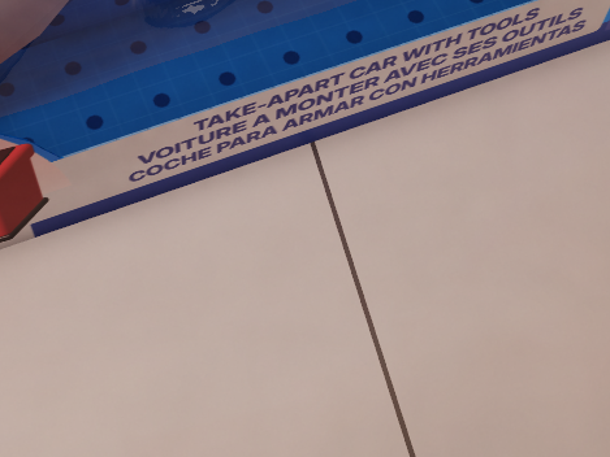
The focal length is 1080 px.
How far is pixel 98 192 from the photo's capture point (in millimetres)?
361

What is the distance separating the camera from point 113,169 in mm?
353

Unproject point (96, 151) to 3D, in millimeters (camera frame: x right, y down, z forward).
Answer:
(-66, -25, 339)

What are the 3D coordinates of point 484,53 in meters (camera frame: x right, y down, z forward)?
(0.063, -0.062, 0.390)

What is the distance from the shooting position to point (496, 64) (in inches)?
15.76

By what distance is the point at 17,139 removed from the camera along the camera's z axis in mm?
316

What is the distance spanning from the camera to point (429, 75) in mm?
387

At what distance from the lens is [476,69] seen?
1.304 ft

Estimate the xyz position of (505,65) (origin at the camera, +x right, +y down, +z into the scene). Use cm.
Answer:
(7.3, -6.0, 40.4)

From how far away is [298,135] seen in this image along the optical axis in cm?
38.5

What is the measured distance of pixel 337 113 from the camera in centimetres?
38.3

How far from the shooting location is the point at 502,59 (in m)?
0.40
